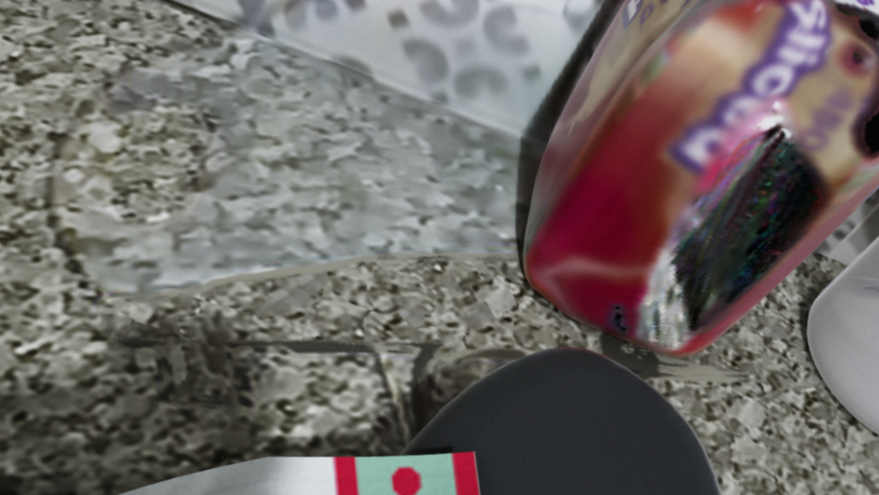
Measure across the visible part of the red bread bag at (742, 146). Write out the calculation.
Actual size: about 12.3 cm
Endpoints: (591, 57), (853, 212)
Apparent size = sqrt((853 - 591)^2 + (212 - 57)^2) = 304 px
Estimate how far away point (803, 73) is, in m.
0.343
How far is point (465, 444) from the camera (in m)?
0.298
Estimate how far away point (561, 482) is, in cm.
30.2
